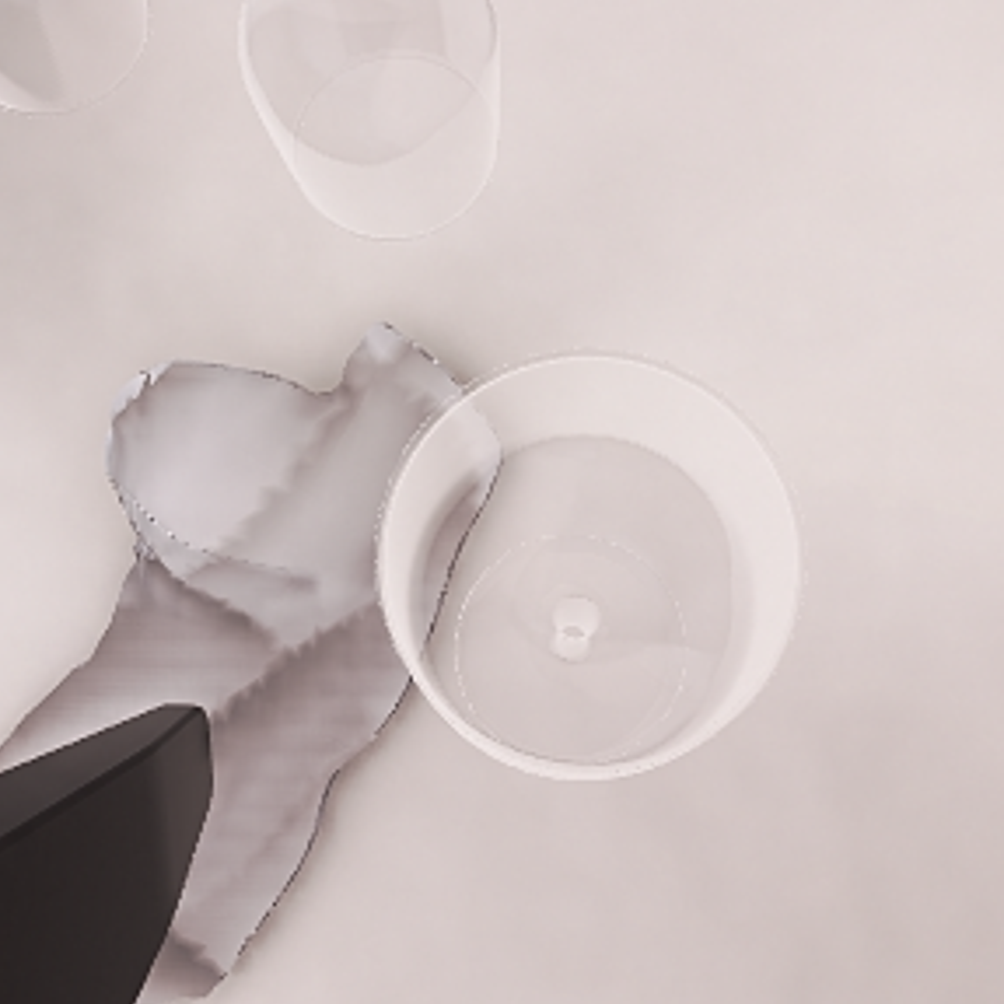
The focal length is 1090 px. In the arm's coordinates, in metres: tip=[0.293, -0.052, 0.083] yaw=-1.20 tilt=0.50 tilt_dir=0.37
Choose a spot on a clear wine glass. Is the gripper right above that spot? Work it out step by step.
Clear wine glass: at (662, 536)
Going straight down, the gripper lands at: (626, 764)
Offset right in the picture ≈ 0.009 m
Offset up in the picture ≈ 0.038 m
Picture right, in the arm's axes = (cos(yaw), sin(yaw)) = (cos(-1.20), sin(-1.20)) = (0.362, -0.932)
Picture up, in the arm's axes = (-sin(yaw), cos(yaw)) = (0.932, 0.362)
Move = offset right * picture right + offset up * picture up = 0.009 * (0.362, -0.932) + 0.038 * (0.932, 0.362) = (0.039, 0.005) m
Goal = tip + move = (0.293, -0.052) + (0.039, 0.005) = (0.332, -0.047) m
Distance to move = sqrt(0.039^2 + 0.005^2) = 0.039 m
Lined up (within 0.02 m)? 0.039 >= 0.02, so no
